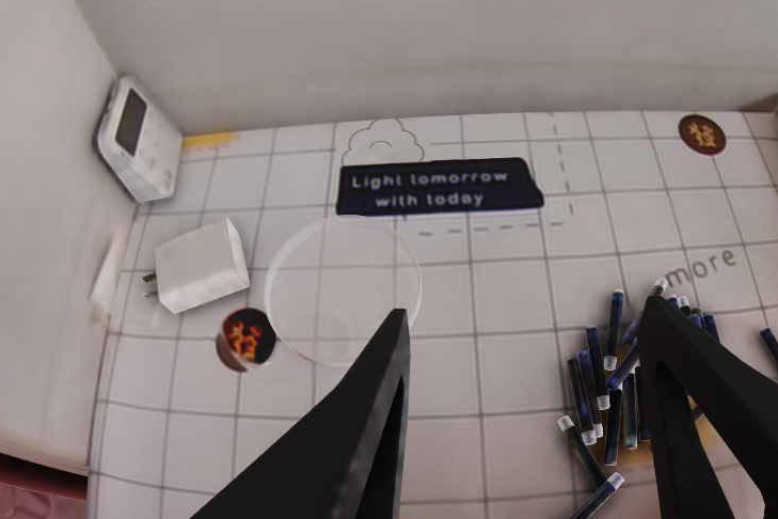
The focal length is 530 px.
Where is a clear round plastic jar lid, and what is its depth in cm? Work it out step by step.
Location: (329, 286)
Edges: (273, 329), (409, 245)
Size in the image = √((409 − 273)² + (329 − 245)²) = 160 px
Real size ≈ 10.2 cm
Distance = focal length × real size ÷ size in the image = 530 × 10.2 ÷ 160 = 33.8 cm
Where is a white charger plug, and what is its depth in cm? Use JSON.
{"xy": [220, 255], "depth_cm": 30.4}
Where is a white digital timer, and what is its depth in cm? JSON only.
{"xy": [131, 121], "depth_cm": 32.5}
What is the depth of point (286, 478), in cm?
6.0
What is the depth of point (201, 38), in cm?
31.2
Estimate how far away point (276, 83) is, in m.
0.356
